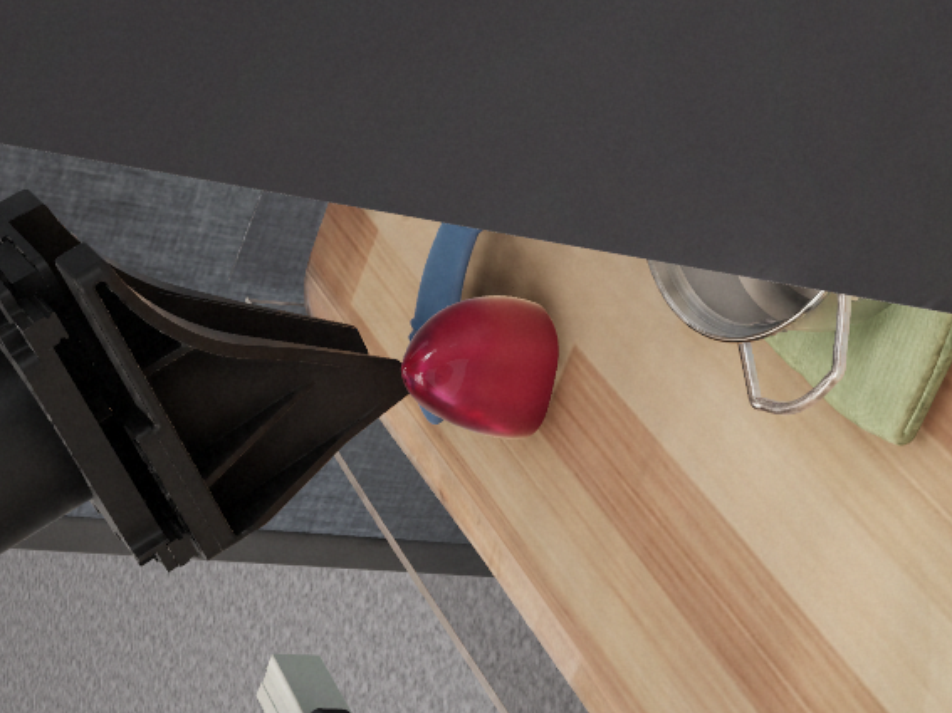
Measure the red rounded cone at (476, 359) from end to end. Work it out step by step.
Real size ≈ 4.5 cm
Opposite edges: (410, 343), (553, 379)
Apparent size = √((553 - 410)² + (379 - 343)²) = 147 px
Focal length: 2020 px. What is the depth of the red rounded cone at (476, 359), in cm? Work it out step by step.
Depth = focal length × real size / apparent size = 2020 × 4.5 / 147 = 61.8 cm
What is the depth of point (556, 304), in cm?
62.1
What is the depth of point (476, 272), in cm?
66.2
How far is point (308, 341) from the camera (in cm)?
65.5
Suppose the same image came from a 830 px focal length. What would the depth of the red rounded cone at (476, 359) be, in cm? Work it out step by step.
Depth = focal length × real size / apparent size = 830 × 4.5 / 147 = 25.4 cm
